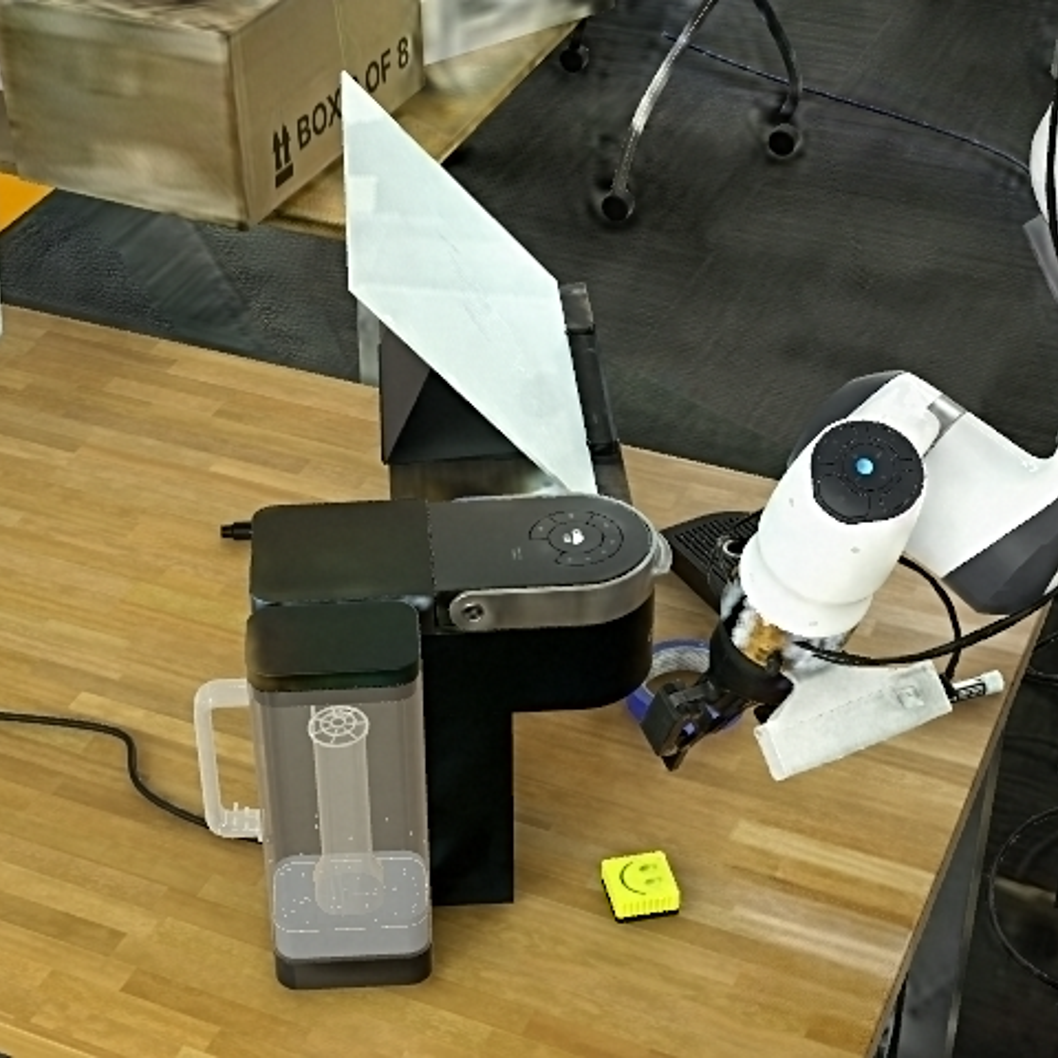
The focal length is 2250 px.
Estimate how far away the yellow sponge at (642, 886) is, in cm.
172.8
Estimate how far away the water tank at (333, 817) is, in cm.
165.7
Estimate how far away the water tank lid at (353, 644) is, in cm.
154.7
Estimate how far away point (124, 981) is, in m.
1.71
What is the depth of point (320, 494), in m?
2.23
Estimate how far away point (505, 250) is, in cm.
207.3
